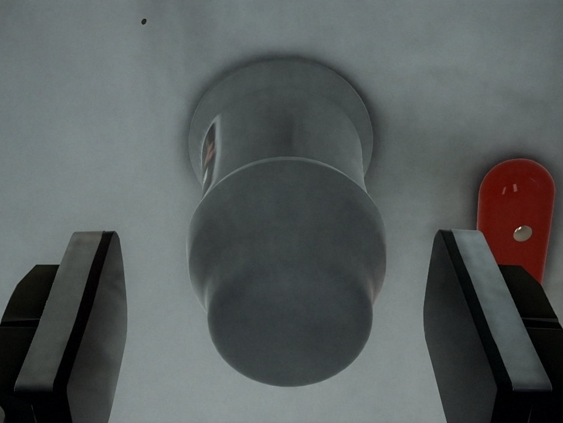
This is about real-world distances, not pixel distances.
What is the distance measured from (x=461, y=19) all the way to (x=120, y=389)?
142 mm

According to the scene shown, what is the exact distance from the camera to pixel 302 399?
23.8 centimetres

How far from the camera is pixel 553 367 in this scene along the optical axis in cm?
10.3

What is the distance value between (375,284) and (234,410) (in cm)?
11.3

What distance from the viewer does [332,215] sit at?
137 mm

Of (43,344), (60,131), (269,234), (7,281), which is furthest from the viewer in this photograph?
(7,281)

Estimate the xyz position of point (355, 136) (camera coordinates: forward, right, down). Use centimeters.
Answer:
(17.6, 1.6, -1.7)

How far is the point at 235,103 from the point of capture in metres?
0.174

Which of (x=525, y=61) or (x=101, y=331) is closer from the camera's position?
(x=101, y=331)

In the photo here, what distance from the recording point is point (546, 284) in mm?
217

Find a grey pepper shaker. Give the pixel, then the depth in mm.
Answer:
[265,296], 127 mm

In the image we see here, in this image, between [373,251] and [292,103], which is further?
[292,103]

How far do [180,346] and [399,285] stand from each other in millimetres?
65

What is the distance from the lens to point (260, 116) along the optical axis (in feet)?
0.540

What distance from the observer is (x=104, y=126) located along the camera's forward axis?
18.9 centimetres

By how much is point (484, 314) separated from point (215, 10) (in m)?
0.099

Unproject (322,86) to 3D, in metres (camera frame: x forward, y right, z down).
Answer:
(0.177, 0.009, -0.028)

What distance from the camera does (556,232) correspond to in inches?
8.21
